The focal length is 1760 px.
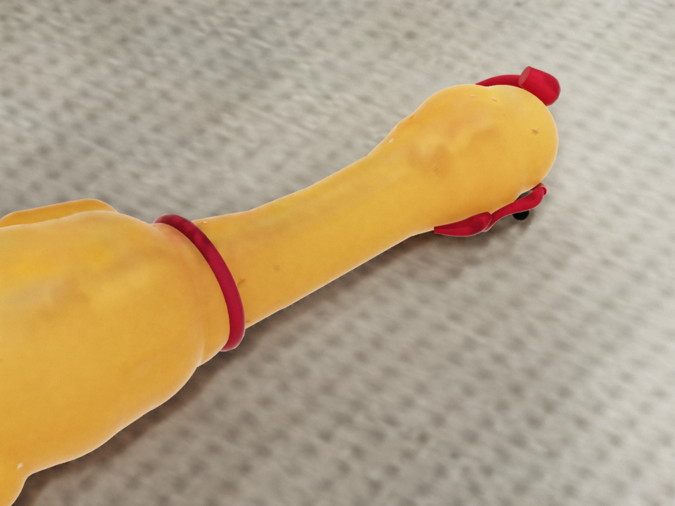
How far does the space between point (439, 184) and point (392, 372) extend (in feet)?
0.207

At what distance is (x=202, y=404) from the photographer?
54.9cm

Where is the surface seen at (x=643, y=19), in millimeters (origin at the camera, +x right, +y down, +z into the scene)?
(116, -89, 671)

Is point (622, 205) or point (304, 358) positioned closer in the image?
point (304, 358)

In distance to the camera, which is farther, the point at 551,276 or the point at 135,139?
the point at 135,139

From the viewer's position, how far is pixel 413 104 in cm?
64.2

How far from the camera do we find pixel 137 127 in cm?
63.6

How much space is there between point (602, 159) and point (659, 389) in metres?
0.104

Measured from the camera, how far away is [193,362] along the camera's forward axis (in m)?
0.527

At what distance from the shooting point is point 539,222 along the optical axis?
60.0 centimetres

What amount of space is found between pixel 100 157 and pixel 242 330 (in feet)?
0.387

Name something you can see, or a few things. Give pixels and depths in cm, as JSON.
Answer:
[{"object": "orange rubber chicken", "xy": [113, 343], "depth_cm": 49.9}]

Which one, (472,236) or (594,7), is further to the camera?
(594,7)

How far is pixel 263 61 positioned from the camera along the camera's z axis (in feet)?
2.165

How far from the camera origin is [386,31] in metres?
0.670

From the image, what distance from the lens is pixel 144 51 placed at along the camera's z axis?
0.665 meters

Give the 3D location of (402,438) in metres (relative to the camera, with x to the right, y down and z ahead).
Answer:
(0.020, 0.057, 0.538)

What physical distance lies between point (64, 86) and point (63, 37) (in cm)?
2.8
